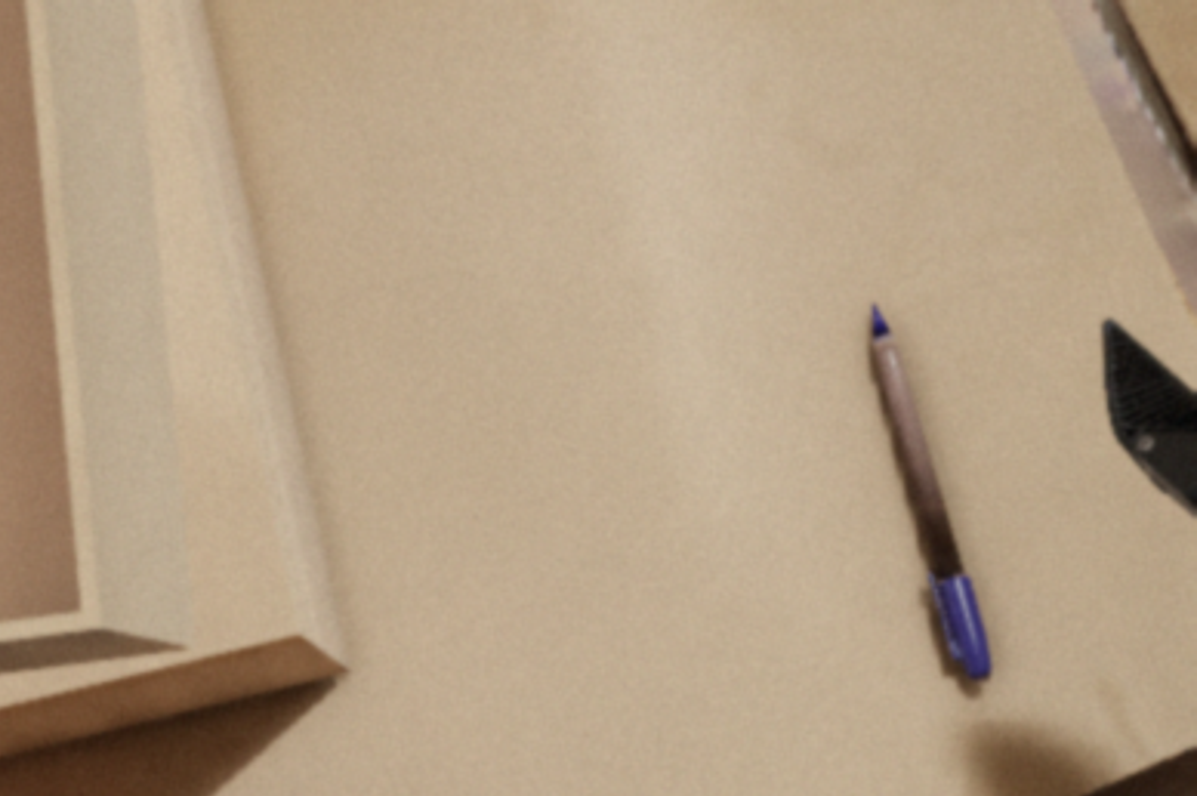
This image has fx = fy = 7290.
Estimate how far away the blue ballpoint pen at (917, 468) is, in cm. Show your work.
Actual size ≈ 13.2 cm
Edges: (873, 311), (979, 684)
Apparent size = √((979 - 873)² + (684 - 311)²) = 388 px
Depth = focal length · actual size / apparent size = 7290 · 13.2 / 388 = 248.0 cm
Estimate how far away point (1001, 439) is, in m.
2.445
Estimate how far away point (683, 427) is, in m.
2.465
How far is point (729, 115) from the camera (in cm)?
247.4
